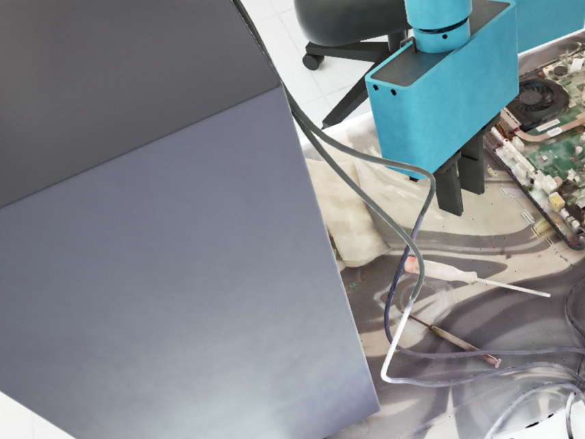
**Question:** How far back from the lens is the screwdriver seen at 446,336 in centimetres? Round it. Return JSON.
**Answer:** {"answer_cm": 56}

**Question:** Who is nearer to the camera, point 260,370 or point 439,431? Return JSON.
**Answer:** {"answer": "point 260,370"}

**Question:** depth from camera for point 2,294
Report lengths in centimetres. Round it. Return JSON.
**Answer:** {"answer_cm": 27}

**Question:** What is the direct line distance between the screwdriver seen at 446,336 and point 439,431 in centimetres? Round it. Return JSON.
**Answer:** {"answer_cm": 8}

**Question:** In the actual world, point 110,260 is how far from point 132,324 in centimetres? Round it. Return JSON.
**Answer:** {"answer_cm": 5}

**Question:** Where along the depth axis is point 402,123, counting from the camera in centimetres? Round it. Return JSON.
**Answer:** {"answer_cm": 46}

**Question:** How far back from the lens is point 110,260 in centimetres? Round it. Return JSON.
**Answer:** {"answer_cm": 28}

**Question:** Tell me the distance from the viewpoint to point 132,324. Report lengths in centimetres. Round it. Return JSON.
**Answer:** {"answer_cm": 31}

